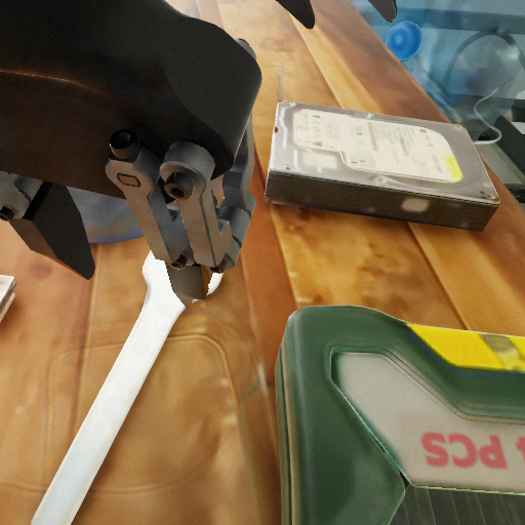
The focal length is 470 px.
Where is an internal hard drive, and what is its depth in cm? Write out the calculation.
Location: (337, 153)
Endpoints: (270, 150), (491, 180)
Apparent size = sqrt((491 - 270)**2 + (180 - 150)**2) = 223 px
Real size ~ 14.9 cm
Depth = focal length * real size / apparent size = 470 * 14.9 / 223 = 31.4 cm
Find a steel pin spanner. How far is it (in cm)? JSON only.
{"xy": [73, 465], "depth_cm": 19.2}
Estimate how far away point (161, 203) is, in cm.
11.1
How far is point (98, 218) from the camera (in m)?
0.287
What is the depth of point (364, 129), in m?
0.353
